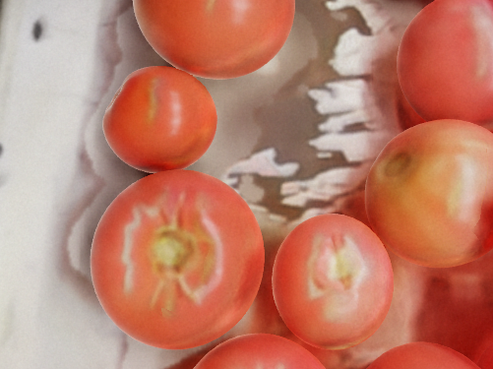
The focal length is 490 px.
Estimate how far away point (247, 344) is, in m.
0.229
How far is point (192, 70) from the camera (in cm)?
27.1
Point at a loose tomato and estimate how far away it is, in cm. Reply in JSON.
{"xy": [175, 221], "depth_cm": 21.9}
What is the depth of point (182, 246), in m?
0.218
